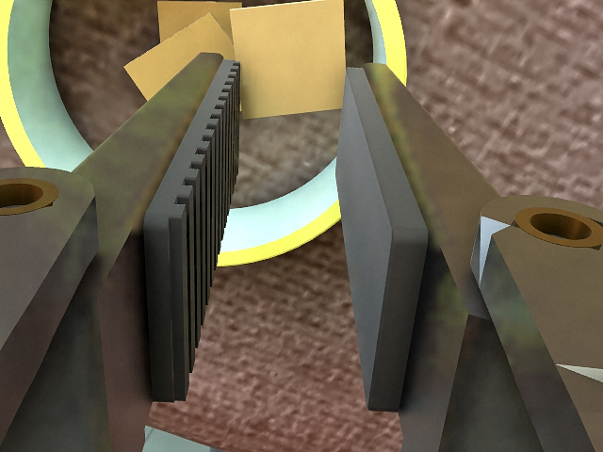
**How far does the camera sit from the small tan square at (272, 62) (mm)? Just the number.**
107

**How far is it from the spot at (169, 139) over to the small tan square at (272, 62) (mm)? Just the number.**
44

**Is the spot at (301, 439) more remote from the camera than the spot at (302, 72)?**
yes

**I want to know how far the spot at (398, 234) is from the camera. [mm] Just the number.**
53

